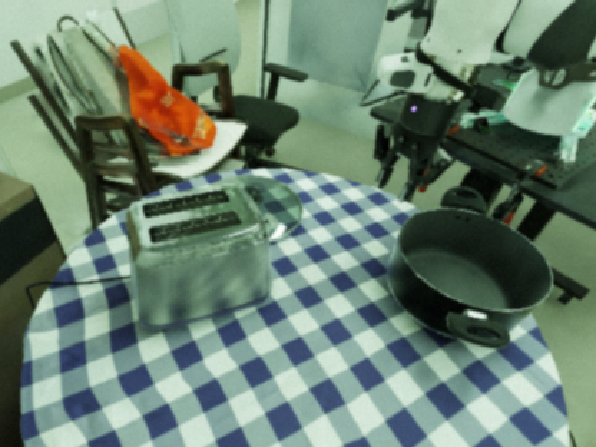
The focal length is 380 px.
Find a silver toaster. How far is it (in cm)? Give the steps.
Position in the image: (209, 245)
Endpoints: (130, 268), (269, 240)
Span in the image = sqrt((269 - 130)^2 + (268 - 240)^2) = 142 px
Physical span ≈ 21.2 cm
Distance from the camera = focal length * physical span / span in the image = 380 * 21.2 / 142 = 56.7 cm
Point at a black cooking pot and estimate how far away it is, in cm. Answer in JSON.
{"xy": [464, 295], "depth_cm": 72.2}
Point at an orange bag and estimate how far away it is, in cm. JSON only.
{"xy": [182, 126], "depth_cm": 143.3}
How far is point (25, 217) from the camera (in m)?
0.928
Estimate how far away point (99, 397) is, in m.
0.576
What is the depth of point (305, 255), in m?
0.792
